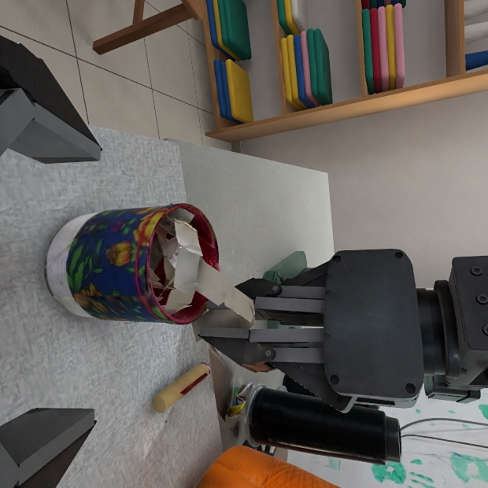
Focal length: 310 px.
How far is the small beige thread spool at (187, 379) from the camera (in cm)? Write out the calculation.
Actual span ≈ 7.1 cm
Edge pixels: (154, 408), (207, 364)
Span in the image = √((207 - 154)² + (408 - 364)²) = 69 px
Distance from the camera = focal length × actual span / span in the image = 310 × 7.1 / 69 = 31.9 cm
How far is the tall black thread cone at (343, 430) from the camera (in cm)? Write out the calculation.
Actual span ≈ 18.7 cm
Edge pixels: (249, 413), (401, 441)
Span in the image = √((401 - 249)² + (441 - 413)²) = 155 px
Distance from the camera = focal length × actual span / span in the image = 310 × 18.7 / 155 = 37.4 cm
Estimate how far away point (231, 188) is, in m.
0.495
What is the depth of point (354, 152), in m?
1.855
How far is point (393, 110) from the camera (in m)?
1.741
